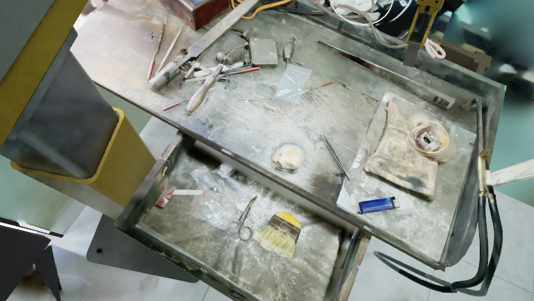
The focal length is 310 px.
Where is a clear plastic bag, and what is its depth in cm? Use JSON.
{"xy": [225, 208], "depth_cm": 70.2}
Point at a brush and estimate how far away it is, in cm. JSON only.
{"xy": [284, 230], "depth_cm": 67.9}
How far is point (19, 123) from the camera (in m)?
0.354
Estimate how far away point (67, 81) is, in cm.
43.8
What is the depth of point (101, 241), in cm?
118.2
